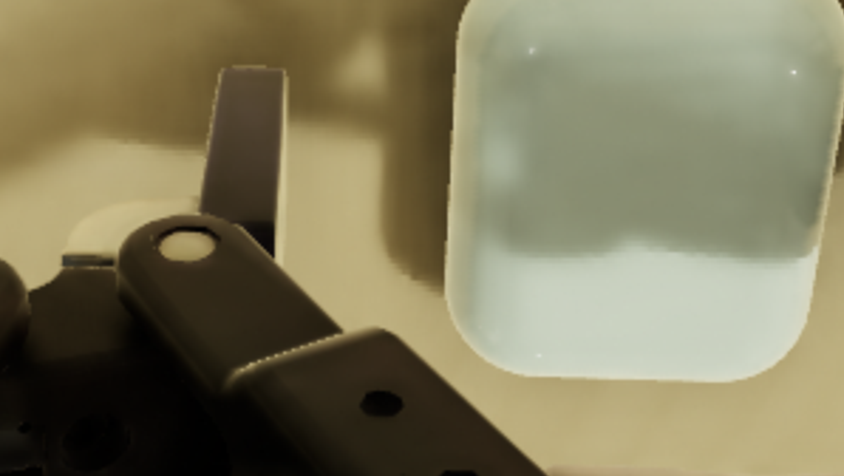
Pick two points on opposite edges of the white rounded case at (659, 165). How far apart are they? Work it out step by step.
Physical size ≈ 4.2 cm
Edge pixels: (450, 155), (831, 174)
Apparent size = √((831 − 450)² + (174 − 155)²) = 381 px
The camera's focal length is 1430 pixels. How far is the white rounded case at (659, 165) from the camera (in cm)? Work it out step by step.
Depth = focal length × physical size / apparent size = 1430 × 4.2 / 381 = 15.8 cm
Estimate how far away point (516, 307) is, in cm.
16.3
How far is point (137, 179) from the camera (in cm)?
18.2
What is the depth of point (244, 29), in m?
0.173
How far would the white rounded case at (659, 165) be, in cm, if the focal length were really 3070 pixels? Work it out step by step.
Depth = focal length × physical size / apparent size = 3070 × 4.2 / 381 = 33.8 cm
